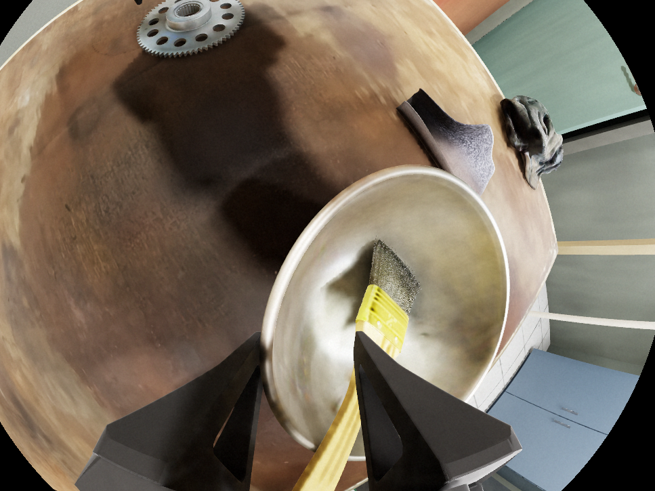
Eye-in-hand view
[request] wrist camera vertical offset from the tool axis to the silver gear wheel at <204, 24>
Use centimetres. Leave out the unit. Count down as positive.
[reply] -20.5
[request] gripper-frame offset to the curled grey sandpaper at <447, 152> (centimetres)? Leave out the unit. Use signs: + is left and down and forward.
[reply] -13.4, -8.3, 14.4
[request] How far does the yellow paint brush at <393, 304> lie from the point of view of this shot (centimetres)? Leave out the unit.
[reply] 15.4
[request] Calculate the end-effector-frame translation, excluding approach, that aligns the gripper with point <248, 191>. Use centimetres. Leave out the unit. Count left and down as positive.
[reply] 4.2, -4.9
